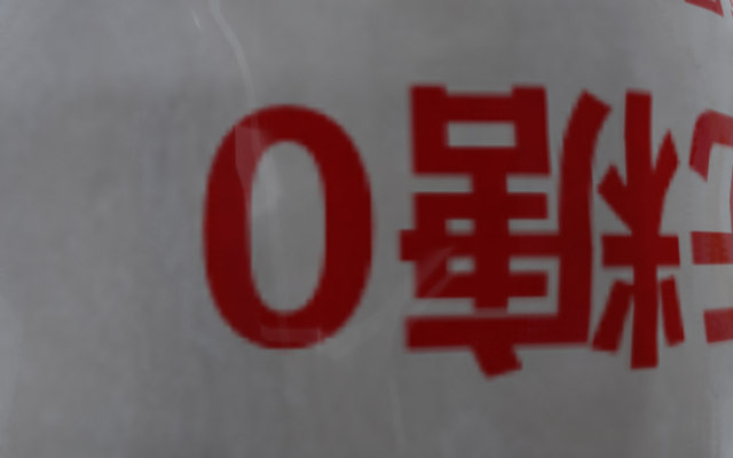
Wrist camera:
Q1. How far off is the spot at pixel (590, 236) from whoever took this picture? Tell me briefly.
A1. Roughly 43 mm.

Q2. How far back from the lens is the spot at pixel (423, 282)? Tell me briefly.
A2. Its depth is about 41 mm.

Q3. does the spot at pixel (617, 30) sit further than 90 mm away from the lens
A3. no

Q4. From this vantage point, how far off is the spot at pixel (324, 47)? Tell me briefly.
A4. Looks like 42 mm.

